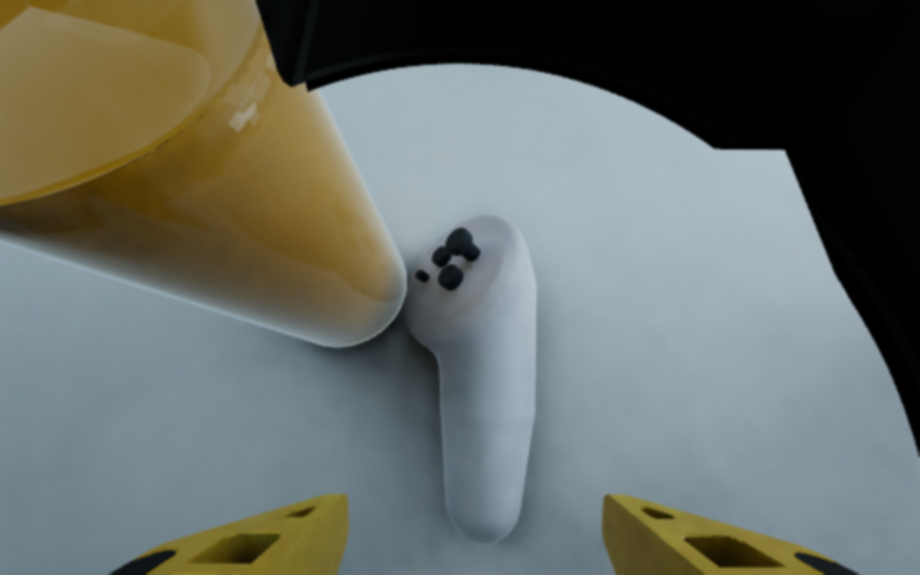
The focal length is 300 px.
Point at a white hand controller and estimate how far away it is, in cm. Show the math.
Location: (466, 282)
Opposite edges: (470, 217), (470, 539)
Size in the image = 539 - 217 = 322 px
Physical size ≈ 12.8 cm
Depth = focal length · physical size / size in the image = 300 · 12.8 / 322 = 11.9 cm
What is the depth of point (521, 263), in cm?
11.3
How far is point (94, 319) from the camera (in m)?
0.161
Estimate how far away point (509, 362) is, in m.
0.109
